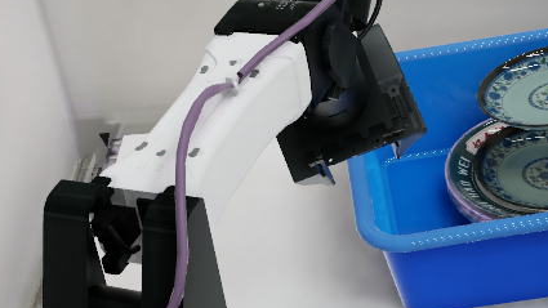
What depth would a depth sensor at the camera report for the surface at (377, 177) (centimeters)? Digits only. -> 138
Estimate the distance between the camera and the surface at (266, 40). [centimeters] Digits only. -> 84
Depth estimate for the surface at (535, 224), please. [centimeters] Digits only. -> 117
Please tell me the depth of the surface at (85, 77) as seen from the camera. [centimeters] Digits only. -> 159
